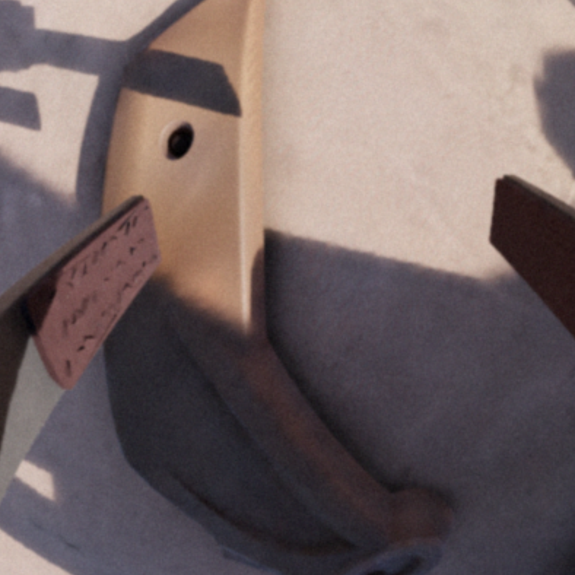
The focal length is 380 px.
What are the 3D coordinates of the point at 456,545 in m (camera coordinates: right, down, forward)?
(0.138, 0.235, 0.263)

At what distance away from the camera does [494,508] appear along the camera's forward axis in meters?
0.249

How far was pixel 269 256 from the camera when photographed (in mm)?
191

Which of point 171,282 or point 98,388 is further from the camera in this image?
point 98,388

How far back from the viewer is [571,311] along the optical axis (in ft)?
0.193

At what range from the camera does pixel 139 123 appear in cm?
15.1

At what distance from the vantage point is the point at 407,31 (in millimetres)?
157

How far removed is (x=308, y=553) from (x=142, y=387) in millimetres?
142

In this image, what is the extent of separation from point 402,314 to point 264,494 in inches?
4.98

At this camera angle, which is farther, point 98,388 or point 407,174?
point 98,388

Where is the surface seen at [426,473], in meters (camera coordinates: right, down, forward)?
(0.092, 0.133, 0.233)

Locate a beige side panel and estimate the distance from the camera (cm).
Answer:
[228, 388], 17.1 cm

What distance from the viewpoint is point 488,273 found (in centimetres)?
19.2

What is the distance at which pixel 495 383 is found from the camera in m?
0.212

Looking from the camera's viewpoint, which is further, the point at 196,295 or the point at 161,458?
the point at 161,458

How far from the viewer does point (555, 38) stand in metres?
0.153

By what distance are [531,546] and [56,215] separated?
49.6 cm

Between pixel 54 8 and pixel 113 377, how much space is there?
21.8cm
